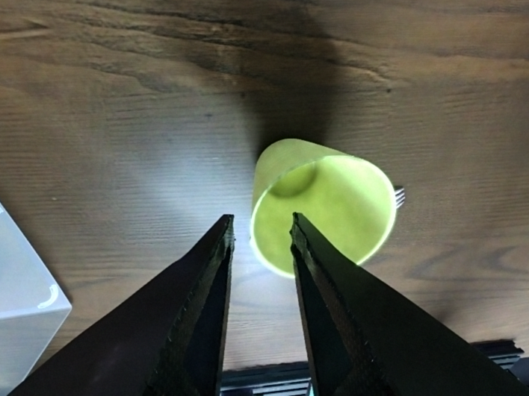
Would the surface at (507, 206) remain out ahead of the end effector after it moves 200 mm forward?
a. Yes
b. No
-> b
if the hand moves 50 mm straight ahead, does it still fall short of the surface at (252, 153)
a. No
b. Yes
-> b
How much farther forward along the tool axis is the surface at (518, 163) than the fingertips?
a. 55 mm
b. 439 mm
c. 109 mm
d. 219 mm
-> c
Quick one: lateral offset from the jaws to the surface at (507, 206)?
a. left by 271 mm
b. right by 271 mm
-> b
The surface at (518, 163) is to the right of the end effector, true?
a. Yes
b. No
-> a
